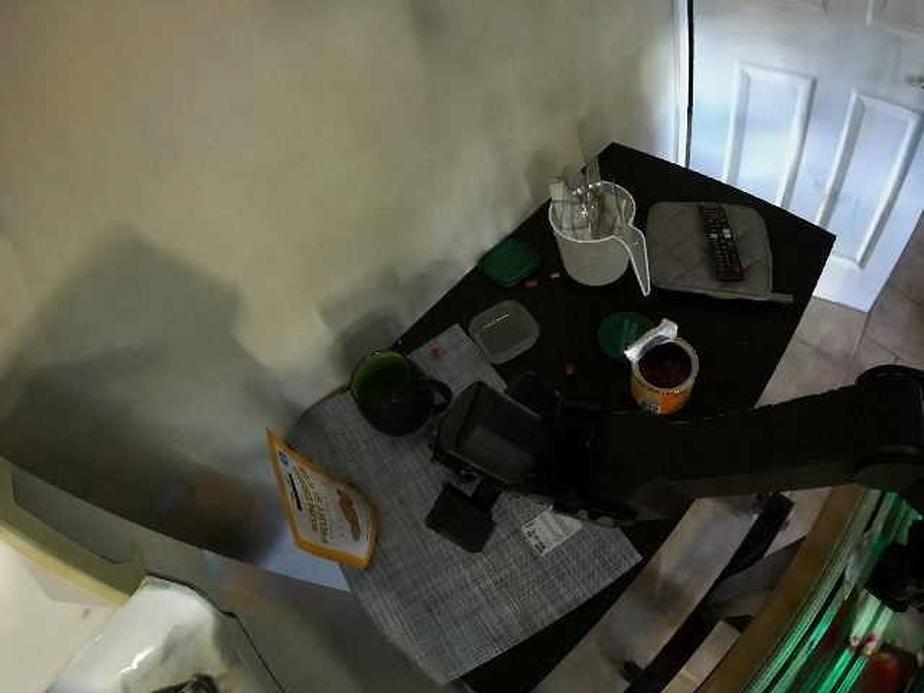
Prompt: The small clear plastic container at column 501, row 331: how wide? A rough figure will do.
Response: Edge to edge, the small clear plastic container at column 501, row 331 spans 9 cm.

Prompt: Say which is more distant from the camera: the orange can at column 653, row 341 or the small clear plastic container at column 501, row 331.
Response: Of the orange can at column 653, row 341 and the small clear plastic container at column 501, row 331, the one with the larger depth is the small clear plastic container.

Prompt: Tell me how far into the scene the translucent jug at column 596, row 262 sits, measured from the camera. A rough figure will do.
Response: From the lens, the translucent jug at column 596, row 262 is about 66 cm away.

